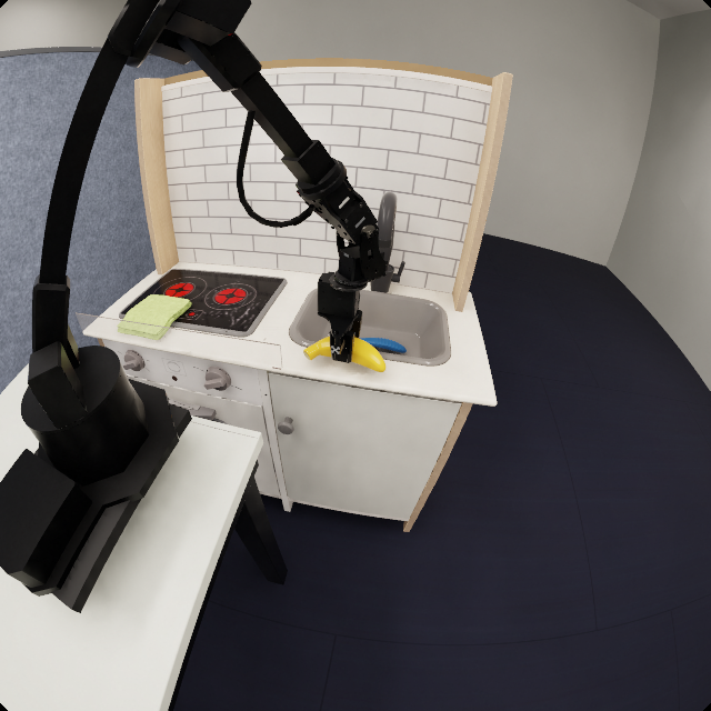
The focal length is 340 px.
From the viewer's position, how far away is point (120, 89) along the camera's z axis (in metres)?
0.814

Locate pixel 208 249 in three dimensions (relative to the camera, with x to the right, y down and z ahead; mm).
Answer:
(-326, -235, 688)

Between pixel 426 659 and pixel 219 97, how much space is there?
1.214m

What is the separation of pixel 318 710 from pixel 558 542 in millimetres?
744

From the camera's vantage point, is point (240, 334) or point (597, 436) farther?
point (597, 436)

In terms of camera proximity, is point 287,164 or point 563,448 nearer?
point 287,164

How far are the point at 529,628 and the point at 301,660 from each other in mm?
534

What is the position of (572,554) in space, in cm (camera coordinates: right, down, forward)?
(60.6, 55.6, 70.8)

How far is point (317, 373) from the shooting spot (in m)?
0.460

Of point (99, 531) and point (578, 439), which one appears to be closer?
point (99, 531)

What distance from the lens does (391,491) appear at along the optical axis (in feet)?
2.075

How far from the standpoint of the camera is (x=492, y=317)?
5.377 feet

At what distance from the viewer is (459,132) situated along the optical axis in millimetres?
476

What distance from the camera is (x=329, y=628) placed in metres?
0.582

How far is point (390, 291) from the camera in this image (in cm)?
65.5

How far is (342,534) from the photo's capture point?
2.528 ft

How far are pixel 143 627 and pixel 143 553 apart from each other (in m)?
0.070
